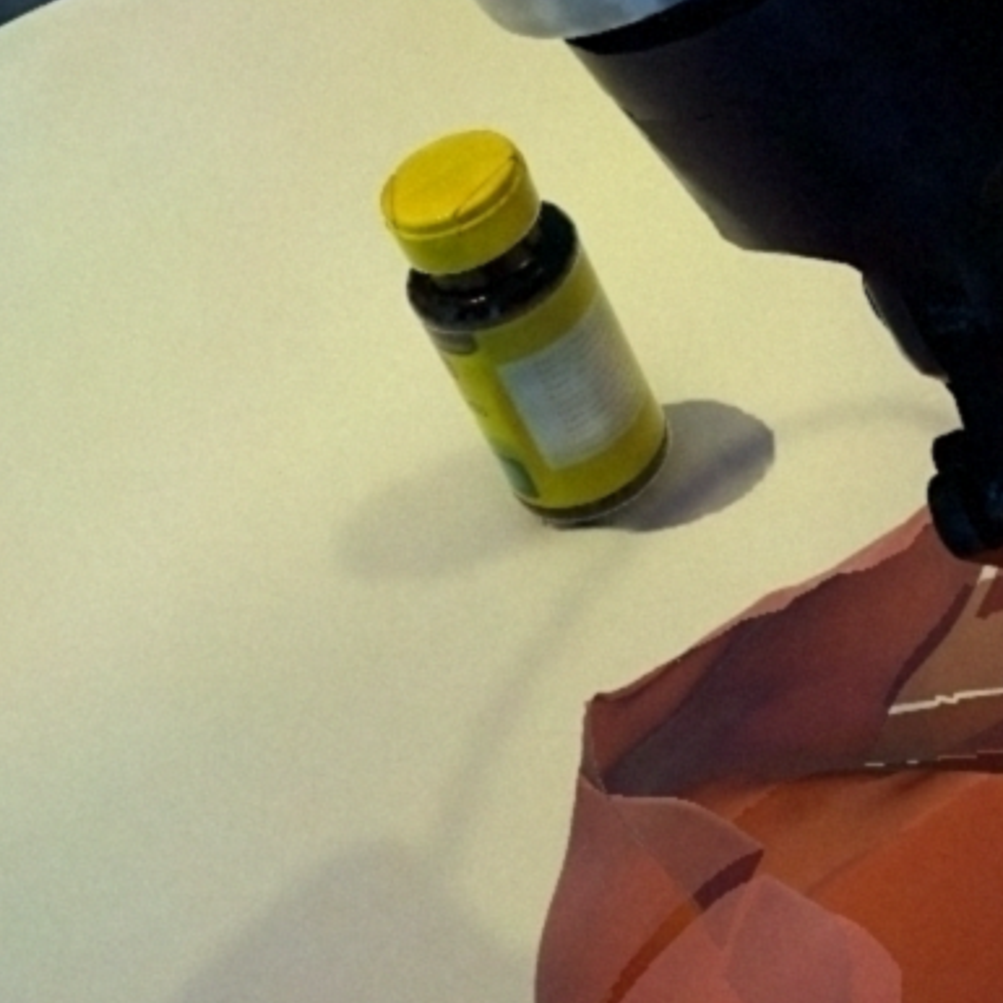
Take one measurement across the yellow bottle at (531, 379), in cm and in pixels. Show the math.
True size ≈ 4.8 cm
Edge pixels: (469, 411), (624, 332)
Size in the image = √((624 - 469)² + (411 - 332)²) = 174 px
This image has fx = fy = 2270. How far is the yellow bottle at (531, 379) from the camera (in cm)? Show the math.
Depth = focal length · true size / size in the image = 2270 · 4.8 / 174 = 62.6 cm
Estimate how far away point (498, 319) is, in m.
0.60
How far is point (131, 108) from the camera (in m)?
0.94
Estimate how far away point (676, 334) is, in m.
0.70
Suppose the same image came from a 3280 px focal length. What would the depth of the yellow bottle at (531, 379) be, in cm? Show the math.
Depth = focal length · true size / size in the image = 3280 · 4.8 / 174 = 90.5 cm
